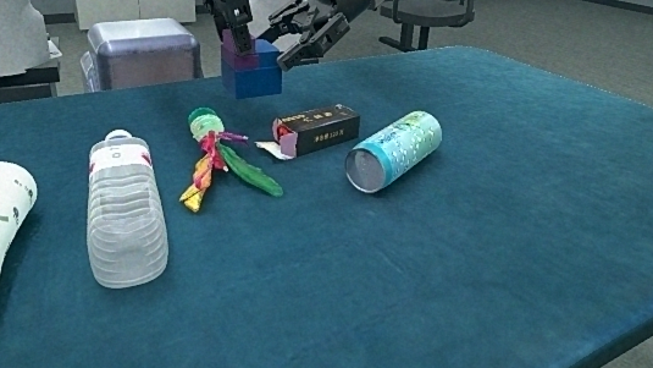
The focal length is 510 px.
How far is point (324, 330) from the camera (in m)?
0.392
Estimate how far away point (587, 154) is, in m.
0.689
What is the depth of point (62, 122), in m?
0.718
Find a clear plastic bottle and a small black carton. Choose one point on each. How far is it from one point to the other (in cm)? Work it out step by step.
Clear plastic bottle: pixel (110, 241), depth: about 39.7 cm
Small black carton: pixel (347, 125), depth: about 68.4 cm
Offset across the image: about 22.1 cm
Depth offset = 68.4 - 39.7 = 28.7 cm
Total distance = sqrt(offset across the image^2 + depth offset^2) = sqrt(22.1^2 + 28.7^2) = 36.2 cm
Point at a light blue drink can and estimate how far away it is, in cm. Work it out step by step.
Location: (380, 149)
Opposite edges: (380, 130), (406, 171)
Apparent size = sqrt((406 - 380)^2 + (171 - 130)^2) = 49 px
Actual size: about 5.6 cm
Distance = focal length * actual size / apparent size = 510 * 5.6 / 49 = 58.3 cm
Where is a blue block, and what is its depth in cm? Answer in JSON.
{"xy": [264, 75], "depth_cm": 66.9}
